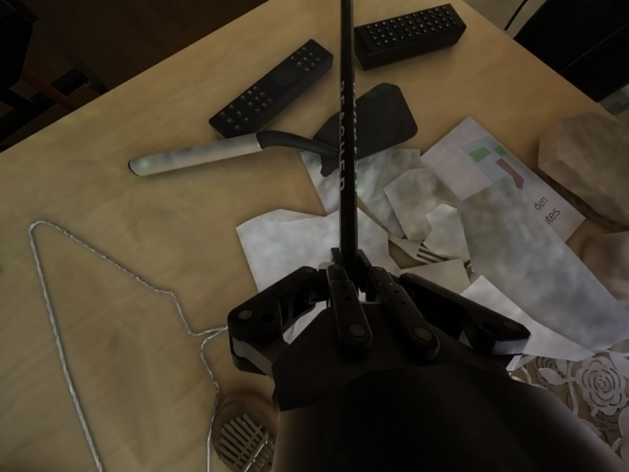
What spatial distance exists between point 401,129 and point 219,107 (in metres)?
0.247

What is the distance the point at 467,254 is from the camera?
8.50 inches

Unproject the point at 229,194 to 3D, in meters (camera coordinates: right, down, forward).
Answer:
(-0.109, -0.053, 0.242)

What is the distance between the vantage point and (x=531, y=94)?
28.9cm

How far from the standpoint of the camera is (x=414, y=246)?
0.231m

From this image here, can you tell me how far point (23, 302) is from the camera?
209 millimetres

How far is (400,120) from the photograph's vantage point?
224 millimetres

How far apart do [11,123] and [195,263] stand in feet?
5.367

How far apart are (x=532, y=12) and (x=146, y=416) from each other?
1.549 m

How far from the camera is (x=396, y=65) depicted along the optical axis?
29.3cm

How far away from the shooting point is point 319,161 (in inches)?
9.97

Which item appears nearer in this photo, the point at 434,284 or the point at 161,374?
the point at 434,284

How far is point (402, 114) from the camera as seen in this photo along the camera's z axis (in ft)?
0.736

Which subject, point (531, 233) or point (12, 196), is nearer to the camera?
point (531, 233)

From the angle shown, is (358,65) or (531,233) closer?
(531,233)

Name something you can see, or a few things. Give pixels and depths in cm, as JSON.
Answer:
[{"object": "small black remote", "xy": [371, 43], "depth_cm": 26.4}, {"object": "spatula", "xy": [161, 162], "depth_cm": 22.4}, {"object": "crumpled paper scrap", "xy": [426, 197], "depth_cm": 21.4}]

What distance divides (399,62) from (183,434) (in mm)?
548

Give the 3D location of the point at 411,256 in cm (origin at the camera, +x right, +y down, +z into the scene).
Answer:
(11.8, 2.4, 23.0)
